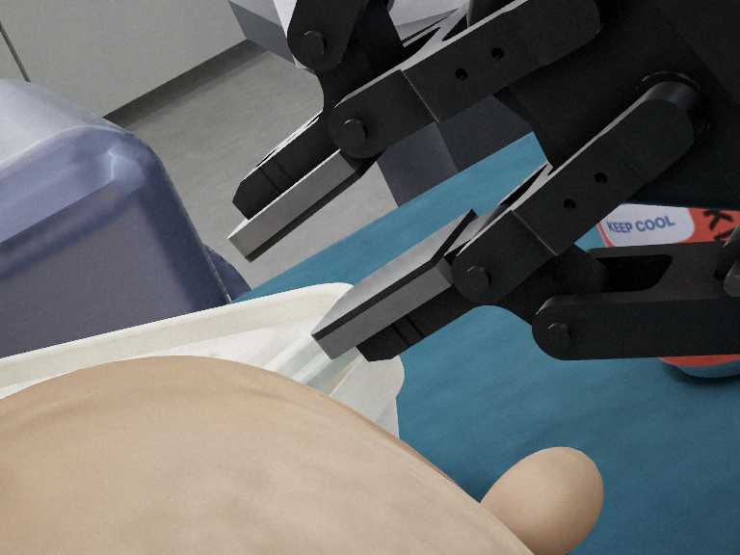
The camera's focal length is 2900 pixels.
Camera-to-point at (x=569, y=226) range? About 537mm.
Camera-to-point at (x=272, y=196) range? About 575mm.
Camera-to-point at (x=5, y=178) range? About 1059mm.
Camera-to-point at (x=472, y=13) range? About 533mm.
